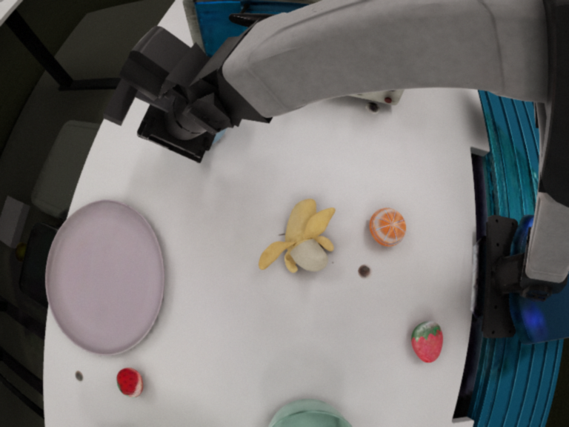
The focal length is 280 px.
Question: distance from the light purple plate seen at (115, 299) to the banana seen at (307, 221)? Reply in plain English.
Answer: Straight line: 338 mm.

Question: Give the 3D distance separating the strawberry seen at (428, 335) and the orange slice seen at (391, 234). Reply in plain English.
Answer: It's about 158 mm.

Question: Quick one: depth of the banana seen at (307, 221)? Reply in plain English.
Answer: I'd say 385 mm.

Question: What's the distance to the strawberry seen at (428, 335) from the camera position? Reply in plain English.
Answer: Roughly 342 mm.

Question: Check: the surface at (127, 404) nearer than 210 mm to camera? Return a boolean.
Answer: False

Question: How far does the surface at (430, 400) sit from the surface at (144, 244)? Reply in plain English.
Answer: It comes to 534 mm.

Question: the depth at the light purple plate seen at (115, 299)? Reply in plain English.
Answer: Estimated at 398 mm.

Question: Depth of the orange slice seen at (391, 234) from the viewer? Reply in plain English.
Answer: I'd estimate 387 mm.

